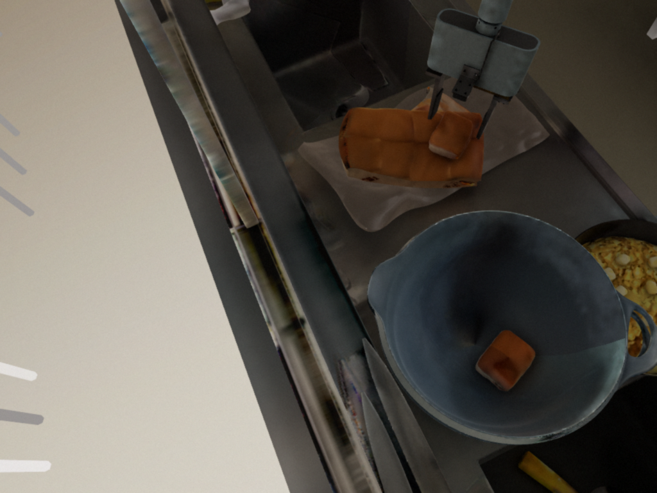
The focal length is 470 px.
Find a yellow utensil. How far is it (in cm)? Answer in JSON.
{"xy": [560, 486], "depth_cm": 96.8}
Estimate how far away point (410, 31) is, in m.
1.283
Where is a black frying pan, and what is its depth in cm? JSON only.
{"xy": [638, 227], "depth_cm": 84.0}
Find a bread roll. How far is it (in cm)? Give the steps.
Pixel: (453, 133)
Edge pixels: (442, 155), (461, 116)
Span in the image = √((461 − 442)² + (155 − 116)²) = 43 px
Real span ≈ 8.2 cm
Depth = focal length × real span / span in the image = 470 × 8.2 / 43 = 89.6 cm
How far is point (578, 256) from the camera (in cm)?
68.8
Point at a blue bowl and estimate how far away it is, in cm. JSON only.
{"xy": [507, 269], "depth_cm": 80.5}
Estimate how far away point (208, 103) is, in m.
0.776
